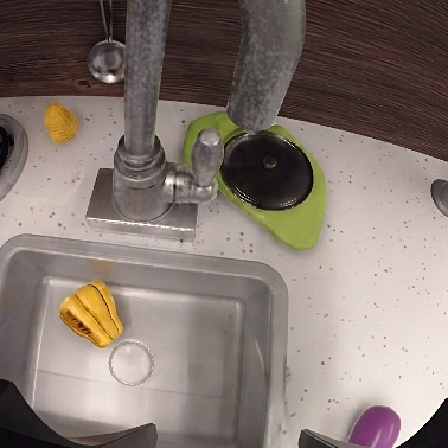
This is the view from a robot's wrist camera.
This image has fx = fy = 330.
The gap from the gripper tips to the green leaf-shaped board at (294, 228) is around 18.5 centimetres.
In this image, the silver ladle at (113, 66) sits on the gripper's left.
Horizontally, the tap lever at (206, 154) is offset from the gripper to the left.
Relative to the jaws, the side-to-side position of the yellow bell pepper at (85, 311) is 12.4 centimetres left.
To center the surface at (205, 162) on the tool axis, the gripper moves 1.9 centimetres left and 11.5 centimetres up.
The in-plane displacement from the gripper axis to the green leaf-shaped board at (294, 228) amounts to 5.1 centimetres right and 5.5 centimetres up.
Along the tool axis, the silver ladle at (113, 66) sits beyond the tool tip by 20.0 centimetres.
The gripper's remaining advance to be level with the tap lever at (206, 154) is 10.2 centimetres.
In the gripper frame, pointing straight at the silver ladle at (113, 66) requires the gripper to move up.
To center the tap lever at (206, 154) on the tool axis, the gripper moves 1.8 centimetres left and 12.1 centimetres up.
